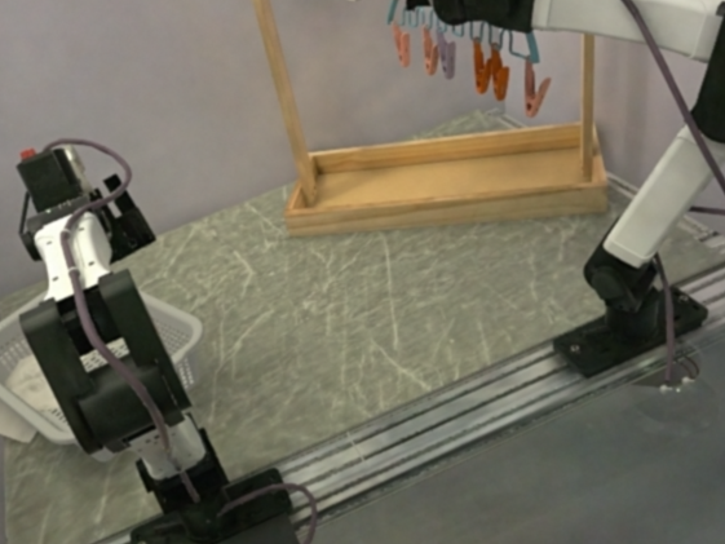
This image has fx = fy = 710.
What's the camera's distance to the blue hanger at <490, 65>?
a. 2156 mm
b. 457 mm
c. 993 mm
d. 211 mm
c. 993 mm
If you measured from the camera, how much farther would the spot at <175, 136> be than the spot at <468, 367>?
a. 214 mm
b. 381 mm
b. 381 mm
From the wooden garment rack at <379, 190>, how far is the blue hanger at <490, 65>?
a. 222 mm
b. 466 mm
b. 466 mm
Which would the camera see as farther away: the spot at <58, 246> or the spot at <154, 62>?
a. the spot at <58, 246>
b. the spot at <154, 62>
b. the spot at <154, 62>
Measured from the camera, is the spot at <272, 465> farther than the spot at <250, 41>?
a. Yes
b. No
b. No
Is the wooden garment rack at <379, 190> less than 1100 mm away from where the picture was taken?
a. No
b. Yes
a. No
